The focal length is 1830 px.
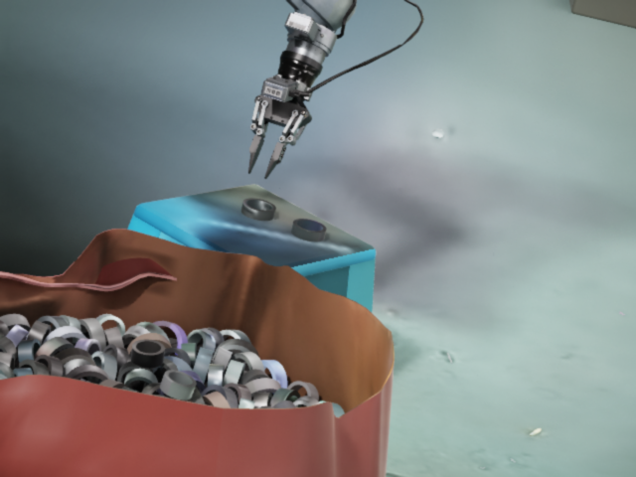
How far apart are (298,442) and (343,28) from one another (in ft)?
4.52

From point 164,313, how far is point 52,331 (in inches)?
5.18

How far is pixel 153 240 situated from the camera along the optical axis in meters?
2.07

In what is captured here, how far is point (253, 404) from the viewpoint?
192.8 centimetres

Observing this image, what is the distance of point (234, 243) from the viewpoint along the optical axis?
107.25 inches

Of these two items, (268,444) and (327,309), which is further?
(327,309)

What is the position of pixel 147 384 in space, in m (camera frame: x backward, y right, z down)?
(-1.963, -0.183, 0.156)

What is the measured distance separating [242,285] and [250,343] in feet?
0.22

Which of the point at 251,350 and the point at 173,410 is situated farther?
the point at 251,350

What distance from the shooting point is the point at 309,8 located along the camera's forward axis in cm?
288.7

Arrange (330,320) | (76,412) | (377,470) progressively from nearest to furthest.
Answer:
(76,412), (377,470), (330,320)

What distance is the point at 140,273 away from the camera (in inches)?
81.53

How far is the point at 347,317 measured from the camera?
1.99m

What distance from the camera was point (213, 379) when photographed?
198.5 centimetres

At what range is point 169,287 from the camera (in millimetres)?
2082

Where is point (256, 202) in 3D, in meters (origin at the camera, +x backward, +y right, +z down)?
(-2.873, -0.096, -0.057)

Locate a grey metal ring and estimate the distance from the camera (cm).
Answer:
(266, 214), 283.5 cm

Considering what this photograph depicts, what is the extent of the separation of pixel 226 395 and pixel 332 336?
142mm

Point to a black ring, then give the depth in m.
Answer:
[148,356], 1.952 m
